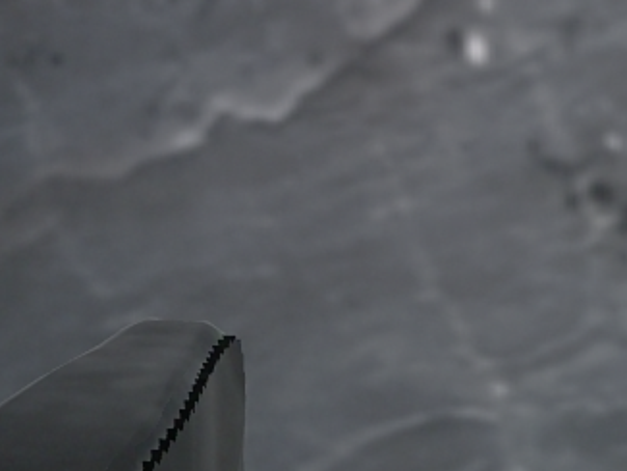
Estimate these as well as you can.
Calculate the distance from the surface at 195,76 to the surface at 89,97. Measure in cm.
1.0 cm
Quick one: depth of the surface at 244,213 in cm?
15.7 cm
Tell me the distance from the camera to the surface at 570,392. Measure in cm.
15.4 cm
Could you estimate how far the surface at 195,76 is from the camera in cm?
15.9 cm
